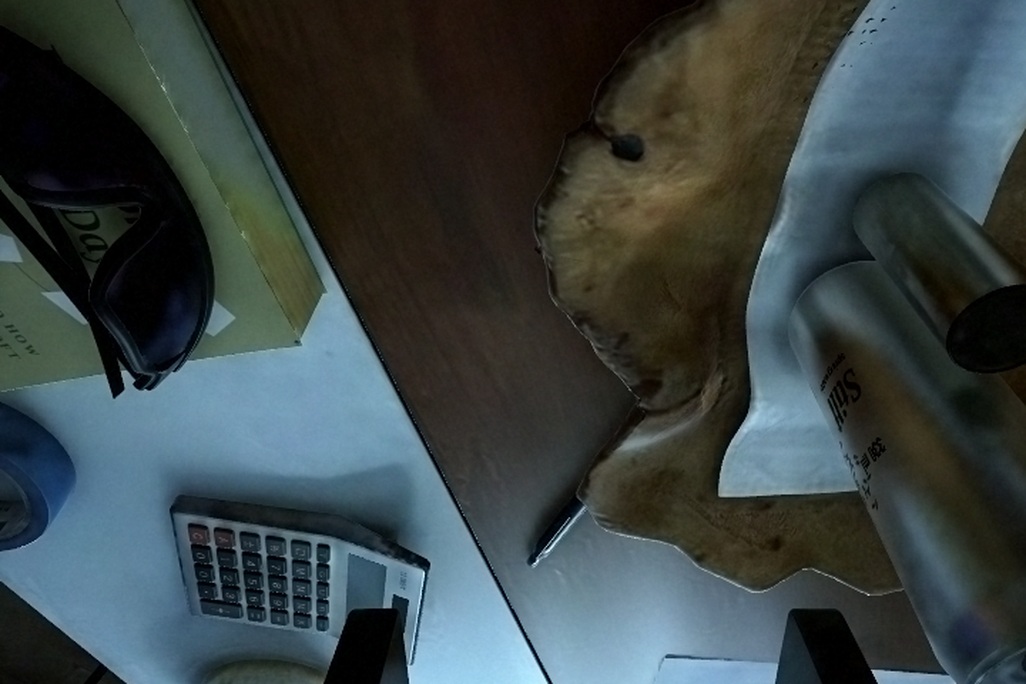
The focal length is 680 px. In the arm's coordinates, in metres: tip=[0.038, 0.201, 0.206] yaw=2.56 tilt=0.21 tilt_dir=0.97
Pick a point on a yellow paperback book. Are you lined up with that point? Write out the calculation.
Yellow paperback book: pixel (134, 20)
Where the gripper would land: (570, 222)
Offset right in the picture: about -0.130 m
Offset up in the picture: about 0.058 m
Picture right, in the arm's axes = (cos(yaw), sin(yaw)) = (cos(2.56), sin(2.56)) = (-0.836, 0.549)
Picture up, in the arm's axes = (-sin(yaw), cos(yaw)) = (-0.549, -0.836)
Move = offset right * picture right + offset up * picture up = -0.130 * (-0.836, 0.549) + 0.058 * (-0.549, -0.836) = (0.077, -0.120) m
Goal = tip + move = (0.038, 0.201) + (0.077, -0.120) = (0.115, 0.081) m
Length of the move = sqrt(0.077^2 + (-0.120)^2) = 0.143 m
Lined up (within 0.02 m)? 0.143 >= 0.02, so no
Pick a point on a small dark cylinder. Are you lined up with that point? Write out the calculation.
Small dark cylinder: pixel (992, 328)
Where the gripper would land: (570, 222)
Offset right in the picture: about 0.119 m
Offset up in the picture: about -0.012 m
Picture right, in the arm's axes = (cos(yaw), sin(yaw)) = (cos(2.56), sin(2.56)) = (-0.836, 0.549)
Picture up, in the arm's axes = (-sin(yaw), cos(yaw)) = (-0.549, -0.836)
Move = offset right * picture right + offset up * picture up = 0.119 * (-0.836, 0.549) + (-0.012) * (-0.549, -0.836) = (-0.093, 0.075) m
Goal = tip + move = (0.038, 0.201) + (-0.093, 0.075) = (-0.055, 0.276) m
Length of the move = sqrt((-0.093)^2 + 0.075^2) = 0.119 m
Lined up (within 0.02 m)? 0.119 >= 0.02, so no
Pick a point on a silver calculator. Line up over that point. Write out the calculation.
Silver calculator: pixel (342, 556)
Where the gripper would land: (570, 222)
Offset right in the picture: about -0.121 m
Offset up in the picture: about -0.223 m
Picture right, in the arm's axes = (cos(yaw), sin(yaw)) = (cos(2.56), sin(2.56)) = (-0.836, 0.549)
Picture up, in the arm's axes = (-sin(yaw), cos(yaw)) = (-0.549, -0.836)
Move = offset right * picture right + offset up * picture up = -0.121 * (-0.836, 0.549) + (-0.223) * (-0.549, -0.836) = (0.224, 0.120) m
Goal = tip + move = (0.038, 0.201) + (0.224, 0.120) = (0.262, 0.321) m
Length of the move = sqrt(0.224^2 + 0.120^2) = 0.254 m
Lined up before the move (within 0.02 m)? 0.254 >= 0.02, so no
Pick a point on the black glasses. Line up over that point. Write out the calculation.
Black glasses: pixel (44, 141)
Where the gripper would land: (570, 222)
Offset right in the picture: about -0.153 m
Offset up in the picture: about 0.031 m
Picture right, in the arm's axes = (cos(yaw), sin(yaw)) = (cos(2.56), sin(2.56)) = (-0.836, 0.549)
Picture up, in the arm's axes = (-sin(yaw), cos(yaw)) = (-0.549, -0.836)
Move = offset right * picture right + offset up * picture up = -0.153 * (-0.836, 0.549) + 0.031 * (-0.549, -0.836) = (0.111, -0.110) m
Goal = tip + move = (0.038, 0.201) + (0.111, -0.110) = (0.149, 0.091) m
Length of the move = sqrt(0.111^2 + (-0.110)^2) = 0.156 m
Lined up before the move (within 0.02 m)? 0.156 >= 0.02, so no
